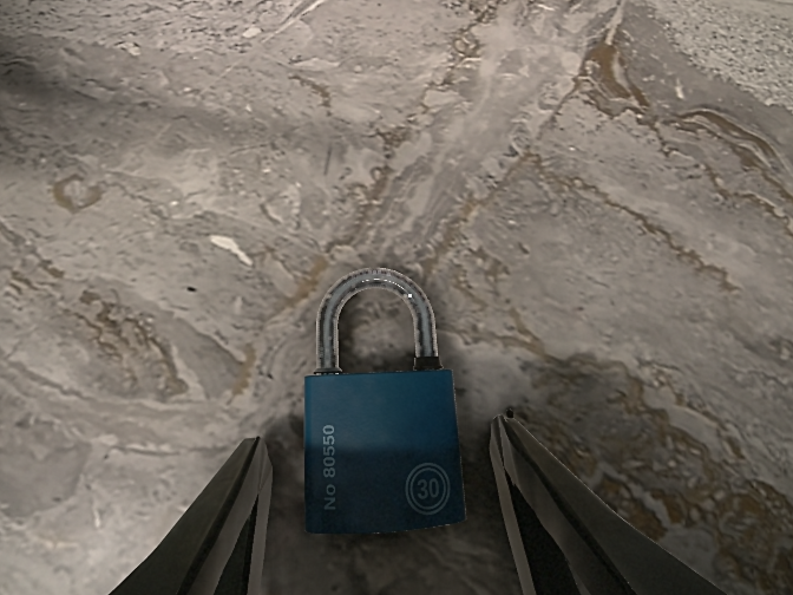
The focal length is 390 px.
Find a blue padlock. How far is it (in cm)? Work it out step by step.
Pixel: (404, 442)
Endpoints: (385, 267), (385, 532)
Span in pixels = 532 - 267 = 265 px
Real span ≈ 6.1 cm
Distance = focal length · real span / span in pixels = 390 · 6.1 / 265 = 9.0 cm
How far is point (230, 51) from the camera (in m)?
0.132
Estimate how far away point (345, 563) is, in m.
0.096
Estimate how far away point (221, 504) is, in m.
0.071
